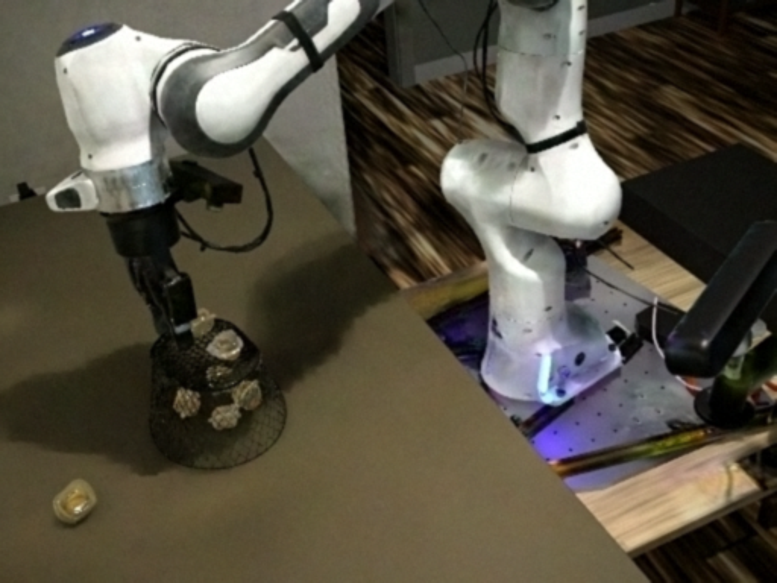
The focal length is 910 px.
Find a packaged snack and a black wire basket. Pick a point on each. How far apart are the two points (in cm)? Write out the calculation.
Packaged snack: pixel (78, 498), depth: about 106.8 cm
Black wire basket: pixel (219, 324), depth: about 119.4 cm
Difference in the image plane: about 24.5 cm
Depth difference = 119.4 - 106.8 = 12.6 cm
Distance = sqrt(difference in the image plane^2 + depth difference^2) = sqrt(24.5^2 + 12.6^2) = 27.6 cm
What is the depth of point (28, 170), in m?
2.30
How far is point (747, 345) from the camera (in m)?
0.68
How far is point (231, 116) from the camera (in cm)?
86.3
